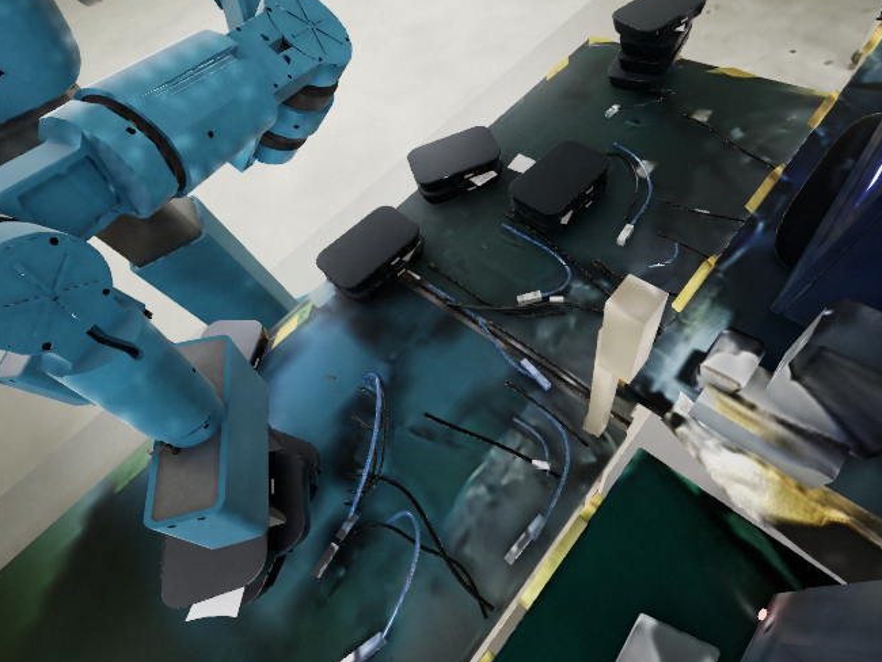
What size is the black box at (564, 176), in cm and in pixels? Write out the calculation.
Physical size ≈ 16.3 cm
Edge pixels: (525, 210), (595, 150)
Apparent size = √((595 - 525)² + (210 - 150)²) = 92 px
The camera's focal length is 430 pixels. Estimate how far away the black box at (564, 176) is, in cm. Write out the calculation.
Distance = focal length × physical size / apparent size = 430 × 16.3 / 92 = 76.2 cm
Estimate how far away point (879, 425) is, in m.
0.315
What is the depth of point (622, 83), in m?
0.882
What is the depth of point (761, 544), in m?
0.329
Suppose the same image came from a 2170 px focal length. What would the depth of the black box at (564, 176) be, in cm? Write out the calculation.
Distance = focal length × physical size / apparent size = 2170 × 16.3 / 92 = 384.5 cm
